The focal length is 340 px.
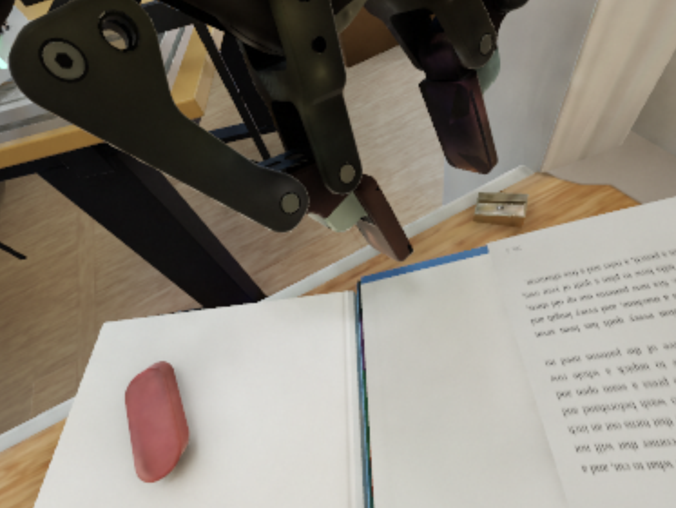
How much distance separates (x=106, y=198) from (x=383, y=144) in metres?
1.08

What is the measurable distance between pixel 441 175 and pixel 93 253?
141.8 cm

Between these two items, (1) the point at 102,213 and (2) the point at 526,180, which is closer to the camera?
(2) the point at 526,180

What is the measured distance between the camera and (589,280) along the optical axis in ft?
0.42

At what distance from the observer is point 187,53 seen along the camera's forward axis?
1.676ft

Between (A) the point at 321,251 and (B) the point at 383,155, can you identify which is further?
(B) the point at 383,155

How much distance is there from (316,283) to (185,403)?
0.10 metres

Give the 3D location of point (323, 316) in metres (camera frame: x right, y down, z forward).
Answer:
(-0.007, 0.033, 0.176)

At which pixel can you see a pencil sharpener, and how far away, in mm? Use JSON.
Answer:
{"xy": [504, 205], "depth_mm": 215}

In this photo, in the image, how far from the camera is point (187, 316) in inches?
7.70

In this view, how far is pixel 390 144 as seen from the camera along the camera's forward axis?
142.1 cm

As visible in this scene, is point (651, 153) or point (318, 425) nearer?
point (318, 425)

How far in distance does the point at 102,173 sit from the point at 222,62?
23.7 cm

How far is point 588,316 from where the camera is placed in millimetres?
123

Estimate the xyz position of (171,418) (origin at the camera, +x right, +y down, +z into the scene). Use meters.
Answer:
(-0.074, 0.074, 0.151)

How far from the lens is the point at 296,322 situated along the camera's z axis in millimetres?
177

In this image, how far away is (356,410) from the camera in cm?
14.6

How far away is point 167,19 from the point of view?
0.45 meters
